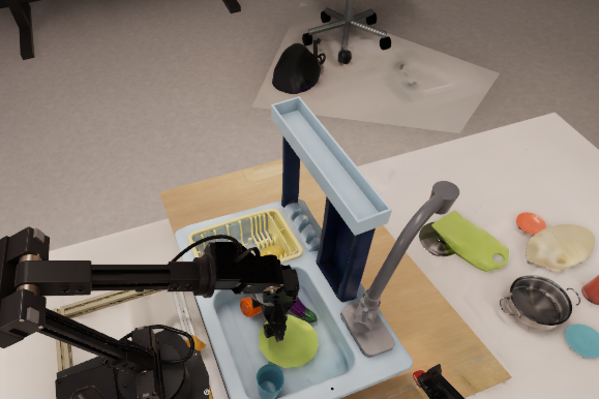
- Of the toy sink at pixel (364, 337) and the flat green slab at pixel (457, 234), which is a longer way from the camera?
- the flat green slab
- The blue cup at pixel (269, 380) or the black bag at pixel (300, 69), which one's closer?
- the blue cup
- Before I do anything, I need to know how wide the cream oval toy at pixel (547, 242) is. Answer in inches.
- 3.5 in
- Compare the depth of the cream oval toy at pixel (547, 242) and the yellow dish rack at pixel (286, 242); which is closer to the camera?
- the yellow dish rack
